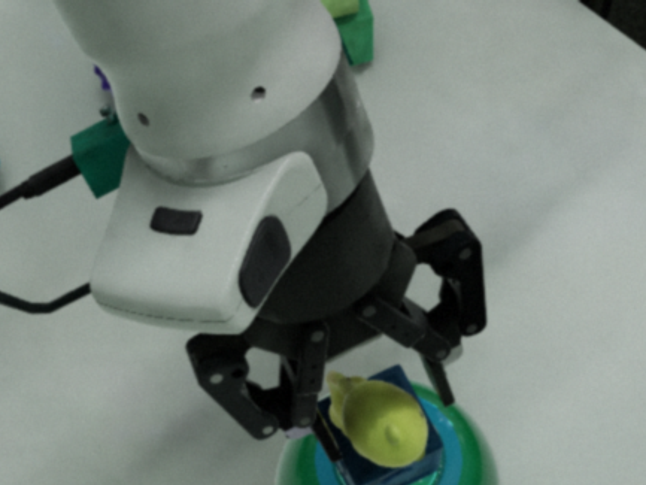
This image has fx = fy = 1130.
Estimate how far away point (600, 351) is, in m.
0.780
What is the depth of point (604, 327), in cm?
78.6
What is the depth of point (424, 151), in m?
0.848
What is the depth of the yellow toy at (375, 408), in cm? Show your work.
Real size ~ 4.0 cm
Endpoints: (365, 457), (382, 380)
Size in pixels = sqrt((382 - 365)**2 + (457 - 380)**2) = 79 px
Distance from the camera = focal length * real size / size in pixels = 1130 * 4.0 / 79 = 57.2 cm
